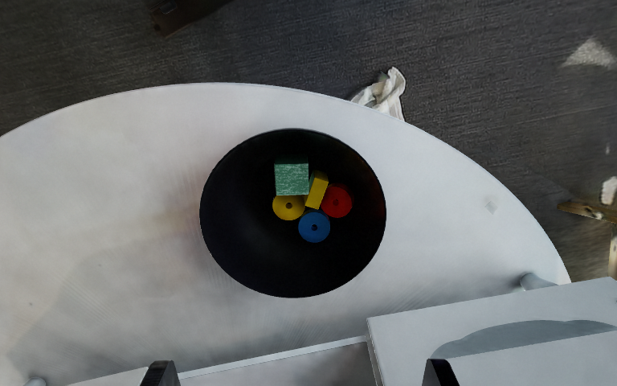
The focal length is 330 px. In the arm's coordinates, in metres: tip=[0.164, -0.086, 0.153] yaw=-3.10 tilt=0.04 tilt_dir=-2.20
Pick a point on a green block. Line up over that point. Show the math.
Green block: at (297, 166)
Going straight down, the gripper lands at: (300, 173)
Error right in the picture ≈ -0.002 m
Error up in the picture ≈ 0.007 m
Picture right, in the arm's axes = (cos(yaw), sin(yaw)) = (cos(-3.10), sin(-3.10)) = (-0.999, -0.042)
Picture up, in the arm's axes = (-sin(yaw), cos(yaw)) = (0.042, -0.999)
Move = error right × picture right + error up × picture up = -0.002 × (-0.999, -0.042) + 0.007 × (0.042, -0.999) = (0.002, -0.007) m
New position = tip + move = (0.164, -0.086) + (0.002, -0.007) = (0.166, -0.093) m
Distance to move = √(0.002² + (-0.007)²) = 0.007 m
Lined up before the move (within 0.02 m)? 0.007 < 0.02, so yes
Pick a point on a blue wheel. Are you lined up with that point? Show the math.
Blue wheel: at (320, 215)
Going straight down, the gripper lands at: (300, 173)
Error right in the picture ≈ 0.021 m
Error up in the picture ≈ -0.053 m
Picture right, in the arm's axes = (cos(yaw), sin(yaw)) = (cos(-3.10), sin(-3.10)) = (-0.999, -0.042)
Picture up, in the arm's axes = (-sin(yaw), cos(yaw)) = (0.042, -0.999)
Move = error right × picture right + error up × picture up = 0.021 × (-0.999, -0.042) + (-0.053) × (0.042, -0.999) = (-0.023, 0.052) m
New position = tip + move = (0.164, -0.086) + (-0.023, 0.052) = (0.141, -0.034) m
Distance to move = √((-0.023)² + 0.052²) = 0.057 m
Lined up (within 0.02 m)? 0.057 ≥ 0.02, so no
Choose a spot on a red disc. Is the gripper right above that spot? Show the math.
Red disc: at (341, 204)
Going straight down, the gripper lands at: (300, 173)
Error right in the picture ≈ 0.042 m
Error up in the picture ≈ -0.038 m
Picture right, in the arm's axes = (cos(yaw), sin(yaw)) = (cos(-3.10), sin(-3.10)) = (-0.999, -0.042)
Picture up, in the arm's axes = (-sin(yaw), cos(yaw)) = (0.042, -0.999)
Move = error right × picture right + error up × picture up = 0.042 × (-0.999, -0.042) + (-0.038) × (0.042, -0.999) = (-0.044, 0.036) m
New position = tip + move = (0.164, -0.086) + (-0.044, 0.036) = (0.120, -0.050) m
Distance to move = √((-0.044)² + 0.036²) = 0.057 m
Lined up (within 0.02 m)? 0.057 ≥ 0.02, so no
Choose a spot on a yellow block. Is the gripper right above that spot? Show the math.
Yellow block: at (316, 194)
Going straight down, the gripper lands at: (300, 173)
Error right in the picture ≈ 0.016 m
Error up in the picture ≈ -0.023 m
Picture right, in the arm's axes = (cos(yaw), sin(yaw)) = (cos(-3.10), sin(-3.10)) = (-0.999, -0.042)
Picture up, in the arm's axes = (-sin(yaw), cos(yaw)) = (0.042, -0.999)
Move = error right × picture right + error up × picture up = 0.016 × (-0.999, -0.042) + (-0.023) × (0.042, -0.999) = (-0.017, 0.022) m
New position = tip + move = (0.164, -0.086) + (-0.017, 0.022) = (0.147, -0.064) m
Distance to move = √((-0.017)² + 0.022²) = 0.028 m
Lined up (within 0.02 m)? 0.028 ≥ 0.02, so no
